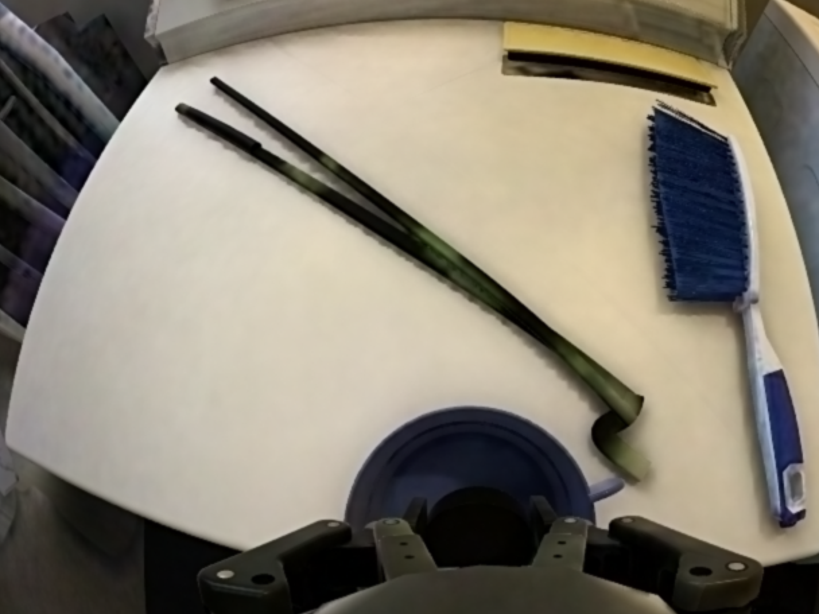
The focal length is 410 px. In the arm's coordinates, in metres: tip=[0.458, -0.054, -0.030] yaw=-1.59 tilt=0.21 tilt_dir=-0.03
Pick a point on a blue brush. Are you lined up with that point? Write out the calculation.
Blue brush: at (706, 170)
Where the gripper would land: (476, 511)
Offset right in the picture ≈ 0.165 m
Offset up in the picture ≈ 0.215 m
Picture right, in the arm's axes = (cos(yaw), sin(yaw)) = (cos(-1.59), sin(-1.59)) = (-0.019, -1.000)
Picture up, in the arm's axes = (-sin(yaw), cos(yaw)) = (1.000, -0.019)
Move = offset right × picture right + offset up × picture up = 0.165 × (-0.019, -1.000) + 0.215 × (1.000, -0.019) = (0.212, -0.169) m
Goal = tip + move = (0.458, -0.054) + (0.212, -0.169) = (0.670, -0.223) m
Length of the move = √(0.212² + (-0.169)²) = 0.271 m
Lined up (within 0.02 m)? 0.271 ≥ 0.02, so no
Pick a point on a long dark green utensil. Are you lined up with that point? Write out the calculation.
Long dark green utensil: at (635, 466)
Where the gripper would land: (476, 511)
Offset right in the picture ≈ 0.086 m
Offset up in the picture ≈ 0.021 m
Picture right, in the arm's axes = (cos(yaw), sin(yaw)) = (cos(-1.59), sin(-1.59)) = (-0.019, -1.000)
Picture up, in the arm's axes = (-sin(yaw), cos(yaw)) = (1.000, -0.019)
Move = offset right × picture right + offset up × picture up = 0.086 × (-0.019, -1.000) + 0.021 × (1.000, -0.019) = (0.019, -0.086) m
Goal = tip + move = (0.458, -0.054) + (0.019, -0.086) = (0.477, -0.140) m
Length of the move = √(0.019² + (-0.086)²) = 0.088 m
Lined up (within 0.02 m)? 0.088 ≥ 0.02, so no
